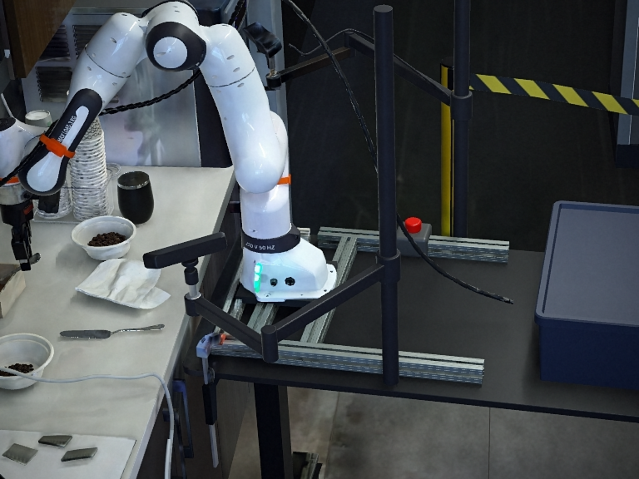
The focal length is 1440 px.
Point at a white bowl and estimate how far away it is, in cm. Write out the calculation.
Pixel: (103, 223)
Opposite edges: (70, 237), (132, 237)
Size in pixels = 132 - 70 = 62 px
Real size ≈ 14.7 cm
Depth = focal length × real size / size in pixels = 1440 × 14.7 / 62 = 341.4 cm
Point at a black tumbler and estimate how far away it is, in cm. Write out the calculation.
Pixel: (141, 194)
Opposite edges: (118, 197), (153, 197)
Size in pixels = 153 - 118 = 35 px
Real size ≈ 8.7 cm
Depth = focal length × real size / size in pixels = 1440 × 8.7 / 35 = 357.9 cm
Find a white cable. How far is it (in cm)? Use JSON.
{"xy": [24, 376], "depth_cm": 293.5}
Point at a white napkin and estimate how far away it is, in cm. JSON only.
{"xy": [143, 293], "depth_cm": 325.2}
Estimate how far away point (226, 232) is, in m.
3.792
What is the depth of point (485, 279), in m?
3.374
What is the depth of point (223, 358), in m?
3.152
